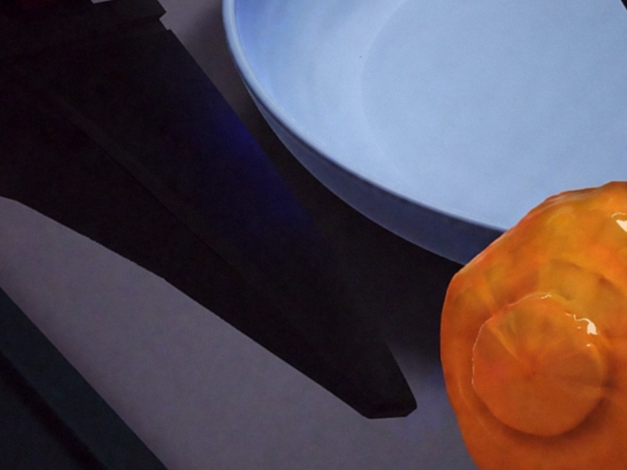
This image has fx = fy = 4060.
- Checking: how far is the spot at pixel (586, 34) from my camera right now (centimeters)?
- Roughly 89.7 centimeters from the viewpoint.
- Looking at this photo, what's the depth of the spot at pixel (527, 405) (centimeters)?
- Roughly 52.3 centimeters from the viewpoint.
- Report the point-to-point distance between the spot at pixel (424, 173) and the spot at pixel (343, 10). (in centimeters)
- Estimated: 6.4 centimeters.
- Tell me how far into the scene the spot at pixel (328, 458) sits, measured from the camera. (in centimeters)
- 78.2 centimeters from the camera.
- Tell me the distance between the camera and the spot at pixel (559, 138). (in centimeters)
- It's roughly 86.3 centimeters from the lens.
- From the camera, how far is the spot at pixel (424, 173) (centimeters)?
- 85.3 centimeters or so.
